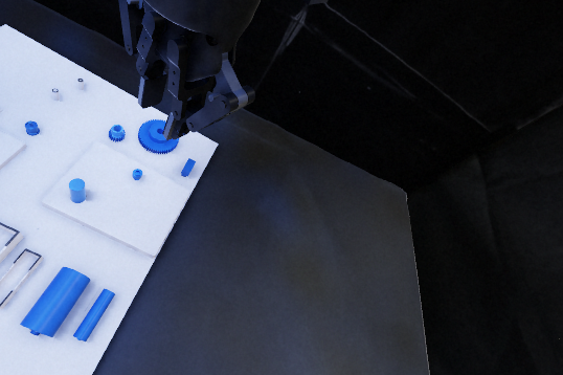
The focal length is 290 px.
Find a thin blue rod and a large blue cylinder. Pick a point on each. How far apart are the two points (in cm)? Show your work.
Thin blue rod: at (96, 309), depth ≈ 30.9 cm
Large blue cylinder: at (67, 281), depth ≈ 29.6 cm
Difference in the image plane ≈ 4.3 cm
Depth difference = 30.9 - 29.6 = 1.3 cm
Distance = √(difference in the image plane² + depth difference²) = √(4.3² + 1.3²) = 4.5 cm
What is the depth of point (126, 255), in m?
0.361
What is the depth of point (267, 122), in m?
0.599
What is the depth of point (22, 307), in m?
0.297
